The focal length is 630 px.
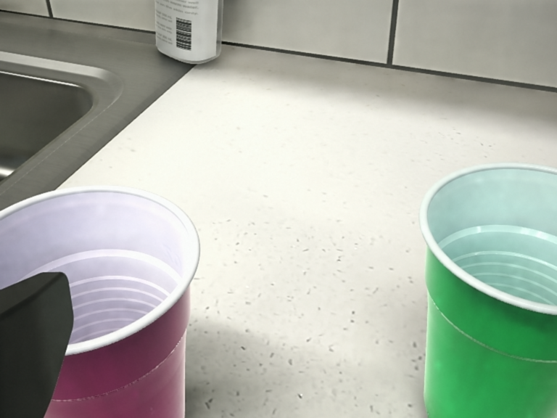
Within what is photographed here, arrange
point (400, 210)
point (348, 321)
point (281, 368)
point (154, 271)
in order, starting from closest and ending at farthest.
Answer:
point (154, 271) < point (281, 368) < point (348, 321) < point (400, 210)

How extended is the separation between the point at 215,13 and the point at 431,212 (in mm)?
413

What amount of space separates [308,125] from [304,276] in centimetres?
19.0

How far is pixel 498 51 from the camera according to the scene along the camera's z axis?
58.9 centimetres

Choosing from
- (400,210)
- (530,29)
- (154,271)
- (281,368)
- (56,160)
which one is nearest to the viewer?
(154,271)

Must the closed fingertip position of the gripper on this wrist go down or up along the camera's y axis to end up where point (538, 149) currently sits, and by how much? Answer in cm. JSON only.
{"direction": "up", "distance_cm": 6.3}

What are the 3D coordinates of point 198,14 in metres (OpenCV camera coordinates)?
(-0.076, -0.183, 0.600)

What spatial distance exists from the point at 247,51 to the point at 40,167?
273mm

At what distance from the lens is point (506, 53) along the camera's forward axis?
0.587 metres

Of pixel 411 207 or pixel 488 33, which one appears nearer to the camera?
pixel 411 207

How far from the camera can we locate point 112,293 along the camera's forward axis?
0.964 feet

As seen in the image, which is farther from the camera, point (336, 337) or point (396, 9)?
point (396, 9)

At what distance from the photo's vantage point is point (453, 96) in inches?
23.13

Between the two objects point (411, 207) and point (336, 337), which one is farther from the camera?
point (411, 207)

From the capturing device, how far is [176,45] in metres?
0.630

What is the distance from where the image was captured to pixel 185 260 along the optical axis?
25.6 centimetres

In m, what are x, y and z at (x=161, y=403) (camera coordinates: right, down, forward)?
(-0.047, 0.077, 0.252)

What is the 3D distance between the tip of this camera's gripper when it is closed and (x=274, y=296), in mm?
274

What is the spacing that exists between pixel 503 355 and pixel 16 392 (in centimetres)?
19.4

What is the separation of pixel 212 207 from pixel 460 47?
0.996 ft

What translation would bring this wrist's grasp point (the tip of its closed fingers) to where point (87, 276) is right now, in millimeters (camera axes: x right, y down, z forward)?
(-93, 15, 176)

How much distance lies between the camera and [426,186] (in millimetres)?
473

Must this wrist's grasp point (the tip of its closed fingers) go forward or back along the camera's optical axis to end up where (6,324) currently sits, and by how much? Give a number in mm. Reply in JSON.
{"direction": "back", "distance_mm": 25}

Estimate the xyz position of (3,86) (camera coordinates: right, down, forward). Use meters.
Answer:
(-0.284, -0.126, 0.655)

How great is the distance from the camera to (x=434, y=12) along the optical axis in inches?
23.20

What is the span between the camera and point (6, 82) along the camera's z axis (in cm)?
65.1

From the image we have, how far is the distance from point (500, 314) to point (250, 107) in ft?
1.268
